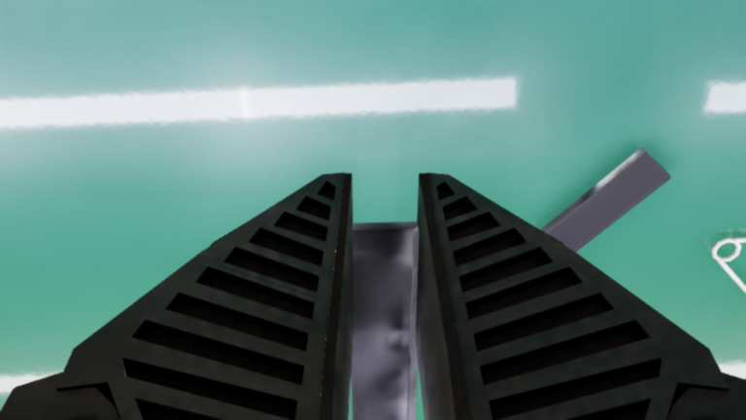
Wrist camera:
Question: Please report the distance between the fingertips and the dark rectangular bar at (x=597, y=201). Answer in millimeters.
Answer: 57 mm

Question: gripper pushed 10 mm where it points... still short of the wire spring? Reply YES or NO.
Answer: YES

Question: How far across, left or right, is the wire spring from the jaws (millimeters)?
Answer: 78 mm right

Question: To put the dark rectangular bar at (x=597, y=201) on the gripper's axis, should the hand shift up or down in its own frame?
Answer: down

